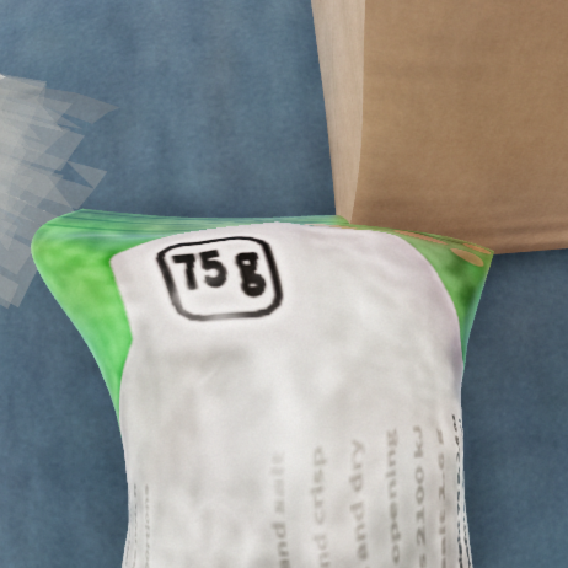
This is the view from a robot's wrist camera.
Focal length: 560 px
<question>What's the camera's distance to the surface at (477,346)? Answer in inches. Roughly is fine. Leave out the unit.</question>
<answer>5</answer>
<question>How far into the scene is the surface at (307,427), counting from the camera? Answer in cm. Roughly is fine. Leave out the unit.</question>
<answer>8</answer>
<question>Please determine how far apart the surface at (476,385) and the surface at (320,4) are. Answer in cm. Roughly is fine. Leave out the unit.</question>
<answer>10</answer>
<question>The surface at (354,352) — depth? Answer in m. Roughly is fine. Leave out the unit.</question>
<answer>0.09</answer>
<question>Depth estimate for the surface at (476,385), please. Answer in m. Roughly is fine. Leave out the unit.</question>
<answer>0.14</answer>
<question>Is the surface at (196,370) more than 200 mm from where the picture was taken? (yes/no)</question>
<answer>no</answer>
